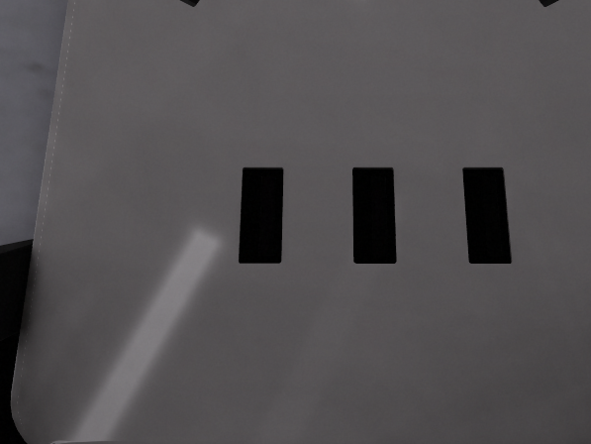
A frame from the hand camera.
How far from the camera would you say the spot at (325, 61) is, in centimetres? approximately 10.3 centimetres
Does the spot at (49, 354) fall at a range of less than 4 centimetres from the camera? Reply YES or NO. NO
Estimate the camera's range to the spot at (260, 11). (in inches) approximately 4.2 inches
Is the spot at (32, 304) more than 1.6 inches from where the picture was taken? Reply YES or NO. YES
